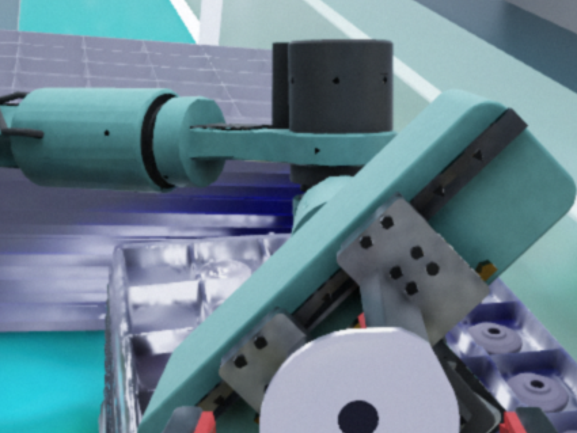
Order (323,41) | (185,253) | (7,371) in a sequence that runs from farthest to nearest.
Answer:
1. (7,371)
2. (185,253)
3. (323,41)

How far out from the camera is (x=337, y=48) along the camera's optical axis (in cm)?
43.9

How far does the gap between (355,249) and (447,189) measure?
0.107 ft

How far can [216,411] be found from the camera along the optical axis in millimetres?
275

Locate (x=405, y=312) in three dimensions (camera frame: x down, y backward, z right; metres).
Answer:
(0.025, -0.233, 0.030)

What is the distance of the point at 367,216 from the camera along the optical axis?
268 mm

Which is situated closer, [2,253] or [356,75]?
[356,75]

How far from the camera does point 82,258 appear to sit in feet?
2.897

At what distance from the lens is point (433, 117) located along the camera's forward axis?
301 mm

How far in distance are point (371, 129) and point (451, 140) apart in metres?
0.187

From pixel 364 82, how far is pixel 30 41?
710mm

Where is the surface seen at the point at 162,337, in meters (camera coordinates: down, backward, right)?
(0.081, -0.617, -0.084)

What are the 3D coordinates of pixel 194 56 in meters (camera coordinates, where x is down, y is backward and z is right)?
(-0.184, -1.054, -0.107)

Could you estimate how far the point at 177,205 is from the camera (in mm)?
875

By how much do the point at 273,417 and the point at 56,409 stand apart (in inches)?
25.84

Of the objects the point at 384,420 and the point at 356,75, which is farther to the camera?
the point at 356,75

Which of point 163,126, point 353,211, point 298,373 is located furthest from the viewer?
point 163,126

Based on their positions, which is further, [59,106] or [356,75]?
[59,106]

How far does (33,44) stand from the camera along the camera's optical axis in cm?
105.9

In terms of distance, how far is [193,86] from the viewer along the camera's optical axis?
37.32 inches

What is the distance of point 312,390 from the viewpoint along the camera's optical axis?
18.7cm

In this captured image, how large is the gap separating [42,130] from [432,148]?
31.7cm
